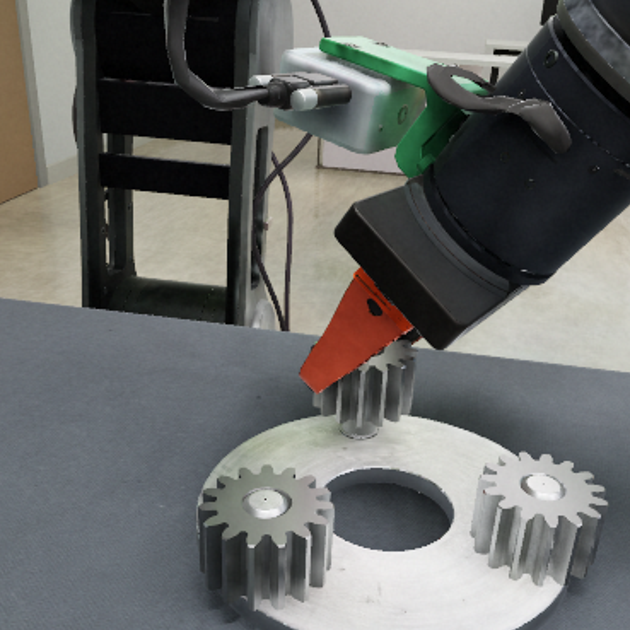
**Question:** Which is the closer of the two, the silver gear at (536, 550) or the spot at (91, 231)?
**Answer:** The silver gear at (536, 550).

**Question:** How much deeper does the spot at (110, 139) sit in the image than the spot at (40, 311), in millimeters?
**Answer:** 333 millimetres.

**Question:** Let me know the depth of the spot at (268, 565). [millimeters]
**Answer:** 226 millimetres.

